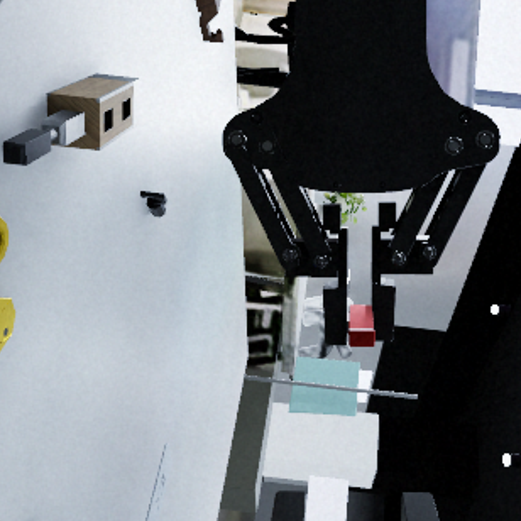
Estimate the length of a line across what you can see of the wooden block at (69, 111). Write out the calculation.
Actual span ≈ 3.4 cm
Opposite edges: (64, 86), (77, 148)
Span in pixels = √((77 − 64)² + (148 − 86)²) = 63 px
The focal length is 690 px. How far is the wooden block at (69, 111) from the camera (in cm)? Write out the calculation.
Depth = focal length × actual span / span in pixels = 690 × 3.4 / 63 = 37.2 cm
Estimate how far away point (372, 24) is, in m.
0.221
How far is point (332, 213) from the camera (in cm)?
23.1
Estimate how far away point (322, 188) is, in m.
0.225
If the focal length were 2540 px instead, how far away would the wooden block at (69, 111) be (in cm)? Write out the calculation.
Depth = focal length × actual span / span in pixels = 2540 × 3.4 / 63 = 137.1 cm
